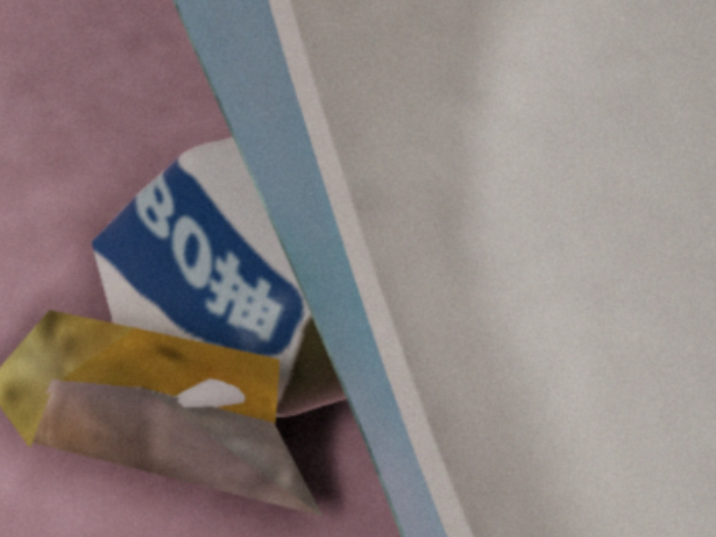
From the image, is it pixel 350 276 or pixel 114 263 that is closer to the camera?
pixel 350 276

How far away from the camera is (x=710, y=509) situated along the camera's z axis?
101 millimetres

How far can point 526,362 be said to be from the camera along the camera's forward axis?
0.103 meters

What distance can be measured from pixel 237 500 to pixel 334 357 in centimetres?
11.9

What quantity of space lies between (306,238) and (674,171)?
0.066 meters

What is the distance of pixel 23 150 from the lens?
0.801 ft

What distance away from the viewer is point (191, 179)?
203 millimetres

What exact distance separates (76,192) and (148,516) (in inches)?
3.84

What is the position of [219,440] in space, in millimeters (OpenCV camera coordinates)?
(-32, 40, 190)

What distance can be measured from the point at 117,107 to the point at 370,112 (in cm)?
16.7

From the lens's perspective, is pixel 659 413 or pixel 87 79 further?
pixel 87 79

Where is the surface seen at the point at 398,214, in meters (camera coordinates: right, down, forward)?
(0.005, -0.007, 0.107)

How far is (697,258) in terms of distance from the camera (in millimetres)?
115

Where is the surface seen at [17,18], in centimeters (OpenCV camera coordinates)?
(-11.6, -8.5, 26.9)

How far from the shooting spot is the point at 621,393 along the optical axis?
0.342 feet

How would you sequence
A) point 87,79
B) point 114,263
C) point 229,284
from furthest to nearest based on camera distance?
point 87,79 > point 114,263 > point 229,284

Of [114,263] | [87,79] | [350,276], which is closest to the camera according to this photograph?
[350,276]

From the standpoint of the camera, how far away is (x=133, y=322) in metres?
0.197

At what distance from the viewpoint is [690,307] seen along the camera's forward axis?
11.2 cm

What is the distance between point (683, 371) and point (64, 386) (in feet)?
0.438

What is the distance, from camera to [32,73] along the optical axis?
0.259 metres

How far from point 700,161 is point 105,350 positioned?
0.127 meters

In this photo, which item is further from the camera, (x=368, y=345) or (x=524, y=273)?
(x=524, y=273)
